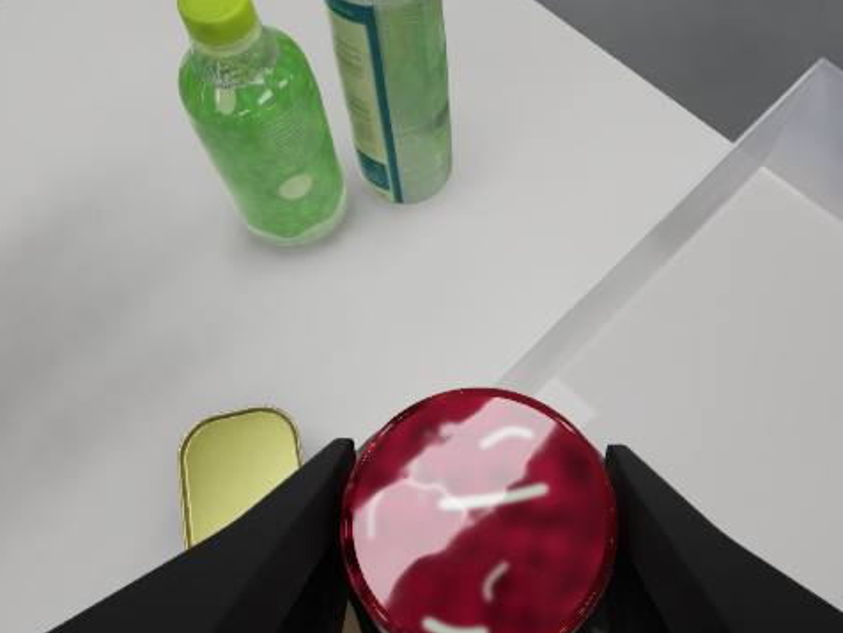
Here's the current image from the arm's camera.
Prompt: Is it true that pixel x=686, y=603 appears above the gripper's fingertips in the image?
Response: no

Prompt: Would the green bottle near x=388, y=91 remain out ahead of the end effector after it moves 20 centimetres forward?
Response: yes

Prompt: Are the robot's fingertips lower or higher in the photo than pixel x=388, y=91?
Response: lower

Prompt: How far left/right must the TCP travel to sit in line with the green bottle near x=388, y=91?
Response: 5 centimetres to the left

